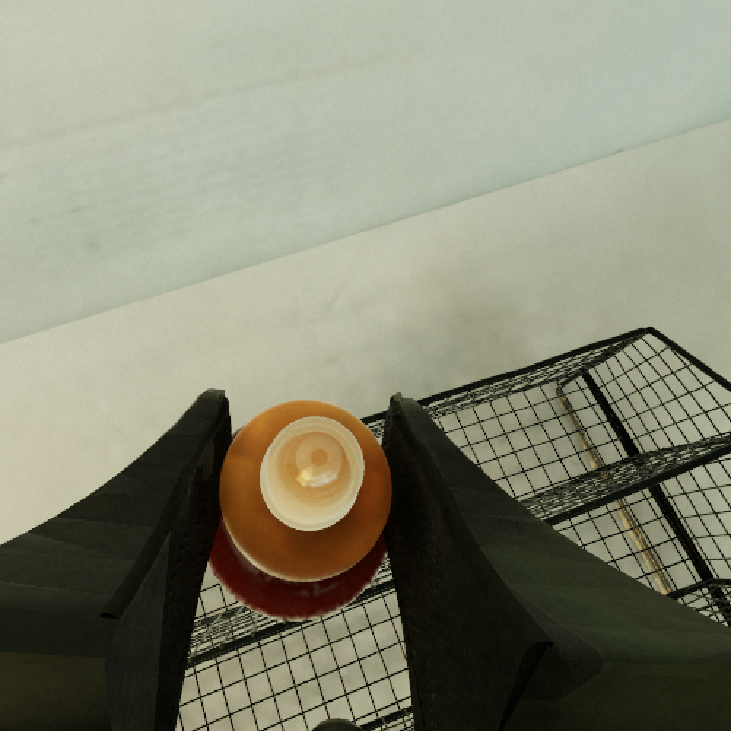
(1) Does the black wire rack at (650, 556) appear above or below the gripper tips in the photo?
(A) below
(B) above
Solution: (A) below
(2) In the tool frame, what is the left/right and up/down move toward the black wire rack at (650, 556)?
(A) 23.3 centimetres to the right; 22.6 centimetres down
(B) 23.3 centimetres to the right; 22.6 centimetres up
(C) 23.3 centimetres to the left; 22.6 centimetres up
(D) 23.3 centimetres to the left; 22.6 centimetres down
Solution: (A) 23.3 centimetres to the right; 22.6 centimetres down
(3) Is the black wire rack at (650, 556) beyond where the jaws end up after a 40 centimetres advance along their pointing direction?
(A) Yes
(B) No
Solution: (B) No
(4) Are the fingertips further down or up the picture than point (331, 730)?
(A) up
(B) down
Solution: (A) up
